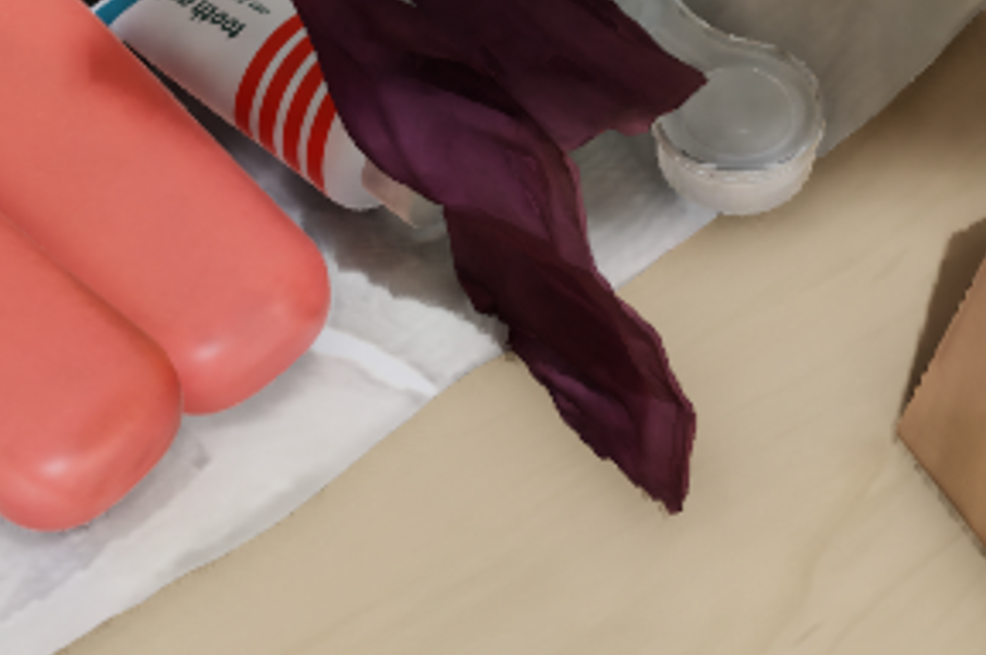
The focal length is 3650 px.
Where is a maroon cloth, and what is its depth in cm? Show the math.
Position in the image: (438, 110)
Edges: (407, 187), (627, 14)
Size in pixels = sqrt((627 - 407)^2 + (187 - 14)^2) = 280 px
Physical size ≈ 4.2 cm
Distance from the camera = focal length * physical size / size in pixels = 3650 * 4.2 / 280 = 54.8 cm
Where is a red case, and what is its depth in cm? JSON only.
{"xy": [29, 356], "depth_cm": 59.9}
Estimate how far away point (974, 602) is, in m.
0.593
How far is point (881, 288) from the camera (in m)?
0.632
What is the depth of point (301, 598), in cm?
59.6
